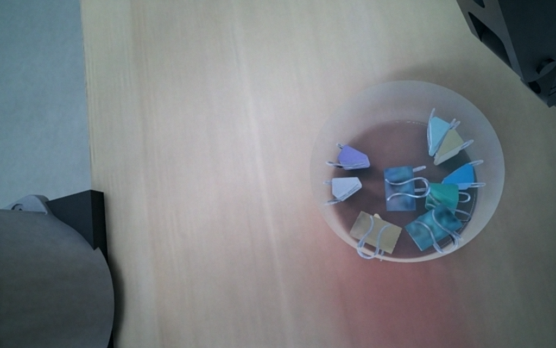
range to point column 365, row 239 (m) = 0.220
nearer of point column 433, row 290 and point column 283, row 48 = point column 433, row 290
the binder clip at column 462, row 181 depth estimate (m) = 0.221
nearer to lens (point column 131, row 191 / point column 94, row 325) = point column 94, row 325
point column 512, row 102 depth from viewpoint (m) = 0.247
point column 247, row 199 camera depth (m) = 0.287
